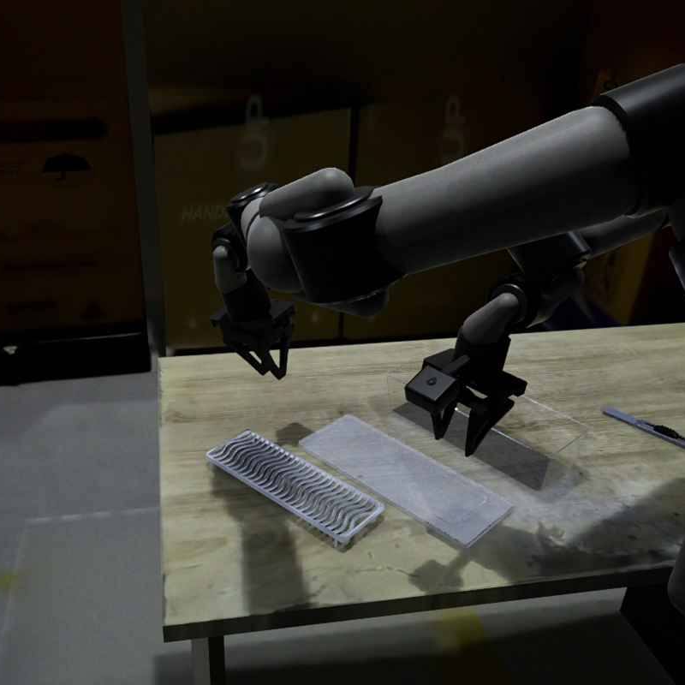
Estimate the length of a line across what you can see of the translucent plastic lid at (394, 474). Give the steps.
Actual span ≈ 28.3 cm
Edge pixels: (315, 431), (492, 527)
Apparent span = √((492 − 315)² + (527 − 431)²) = 201 px
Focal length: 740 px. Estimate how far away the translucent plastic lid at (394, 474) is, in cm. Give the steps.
Distance = focal length × actual span ÷ apparent span = 740 × 28.3 ÷ 201 = 104.2 cm
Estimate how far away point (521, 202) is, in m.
0.49
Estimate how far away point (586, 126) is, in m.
0.48
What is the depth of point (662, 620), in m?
1.61
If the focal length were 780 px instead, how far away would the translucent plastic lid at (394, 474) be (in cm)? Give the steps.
Distance = focal length × actual span ÷ apparent span = 780 × 28.3 ÷ 201 = 109.8 cm
